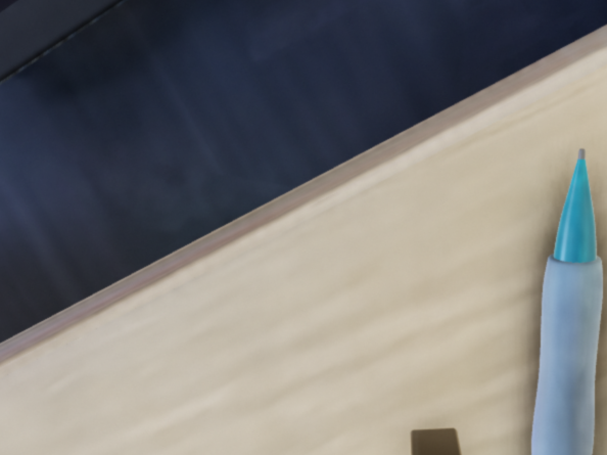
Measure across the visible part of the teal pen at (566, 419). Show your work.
True span ≈ 1.0 cm
Edges: (533, 417), (594, 421)
Span in the image = √((594 − 533)² + (421 − 417)²) = 61 px
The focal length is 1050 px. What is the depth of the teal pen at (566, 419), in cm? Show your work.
Distance from the camera = focal length × true span ÷ span in the image = 1050 × 1.0 ÷ 61 = 17.2 cm
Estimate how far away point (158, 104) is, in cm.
95.2
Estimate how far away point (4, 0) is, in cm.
16.6
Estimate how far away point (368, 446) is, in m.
0.19
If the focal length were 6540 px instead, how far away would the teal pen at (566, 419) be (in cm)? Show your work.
Distance from the camera = focal length × true span ÷ span in the image = 6540 × 1.0 ÷ 61 = 107.2 cm
